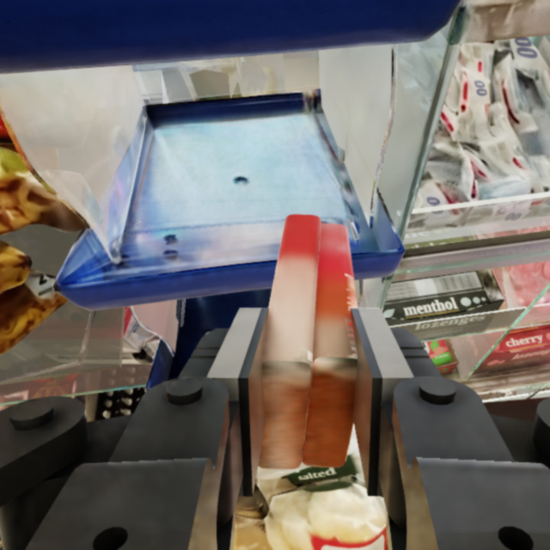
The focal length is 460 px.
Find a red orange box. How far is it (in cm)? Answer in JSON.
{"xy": [340, 350], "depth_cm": 9.4}
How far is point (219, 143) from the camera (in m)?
0.361
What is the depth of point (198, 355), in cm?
9.0
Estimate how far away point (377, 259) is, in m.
0.215
